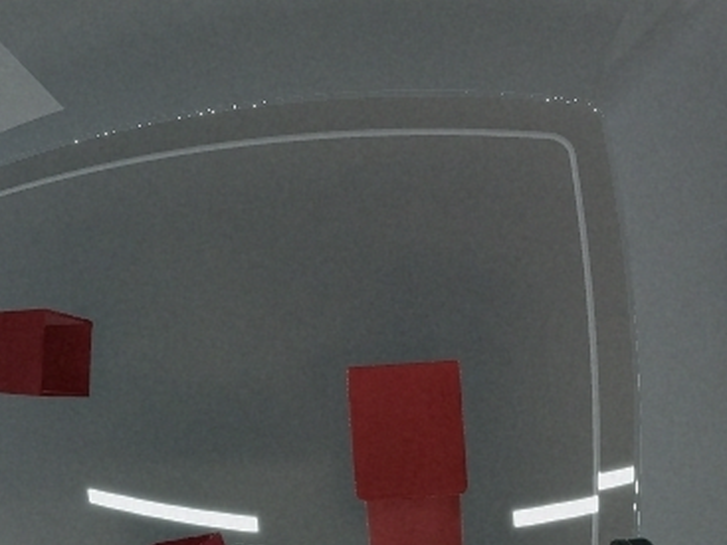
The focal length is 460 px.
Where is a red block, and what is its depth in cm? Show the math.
Location: (422, 442)
Opposite edges: (352, 465), (465, 457)
Size in the image = sqrt((465 - 352)^2 + (465 - 457)^2) = 113 px
True size: about 3.1 cm
Depth = focal length * true size / size in the image = 460 * 3.1 / 113 = 12.6 cm
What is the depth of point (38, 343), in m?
0.125
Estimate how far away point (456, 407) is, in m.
0.127
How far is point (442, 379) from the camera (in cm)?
12.7
